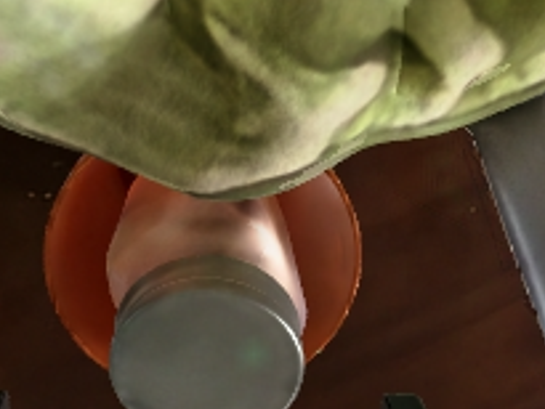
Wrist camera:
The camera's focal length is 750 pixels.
Next, the distance between the surface at (x=208, y=128) and the surface at (x=304, y=256). Give it in m. A rough figure will do. Number only.
Answer: 0.07
Next, the distance between the surface at (x=219, y=208) and the surface at (x=176, y=391). Give it in m. A rough figure will do. Number only.
Answer: 0.04
Next, the distance between the surface at (x=376, y=107) and the surface at (x=136, y=235). Give it in m. A rough figure will do. Number only.
Answer: 0.06
Is it more than 0.1 metres from the camera to the surface at (x=304, y=256)? Yes or no?
Answer: yes
